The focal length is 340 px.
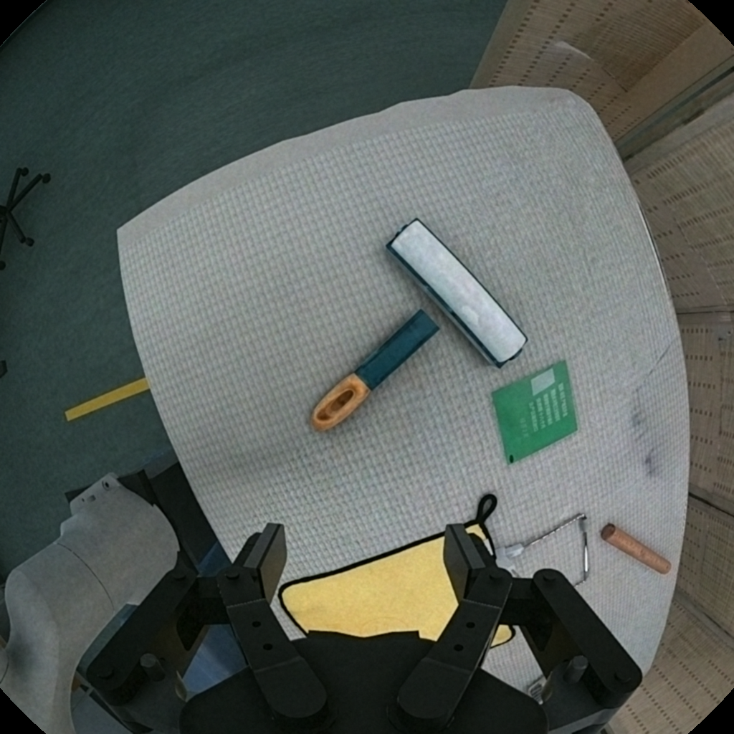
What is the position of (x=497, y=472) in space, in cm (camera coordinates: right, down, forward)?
(14.9, 12.0, 35.1)

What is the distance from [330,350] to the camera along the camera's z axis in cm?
34.4

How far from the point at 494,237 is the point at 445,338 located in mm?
126

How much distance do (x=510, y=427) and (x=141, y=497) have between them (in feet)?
1.53

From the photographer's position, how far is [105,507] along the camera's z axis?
0.987 feet

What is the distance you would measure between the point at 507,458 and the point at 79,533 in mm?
502

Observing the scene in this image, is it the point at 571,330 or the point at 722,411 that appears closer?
the point at 571,330

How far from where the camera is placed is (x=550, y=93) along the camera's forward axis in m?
0.31

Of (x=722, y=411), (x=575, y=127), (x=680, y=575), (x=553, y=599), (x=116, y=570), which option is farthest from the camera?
(x=680, y=575)

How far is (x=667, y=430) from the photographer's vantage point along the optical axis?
0.34m

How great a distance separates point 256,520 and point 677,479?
0.63 meters

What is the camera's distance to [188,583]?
0.08 meters

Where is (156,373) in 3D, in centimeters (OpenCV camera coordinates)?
(-25.3, 0.7, 35.0)

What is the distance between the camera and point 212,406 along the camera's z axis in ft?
1.15

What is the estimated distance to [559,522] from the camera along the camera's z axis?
356 mm

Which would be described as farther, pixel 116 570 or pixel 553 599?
pixel 116 570

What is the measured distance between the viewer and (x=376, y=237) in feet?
1.09

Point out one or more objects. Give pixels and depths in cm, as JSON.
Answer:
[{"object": "lint roller", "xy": [446, 268], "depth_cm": 28.4}, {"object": "brown wooden stick", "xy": [632, 549], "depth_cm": 33.3}, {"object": "green flat packet", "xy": [522, 417], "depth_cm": 34.0}]
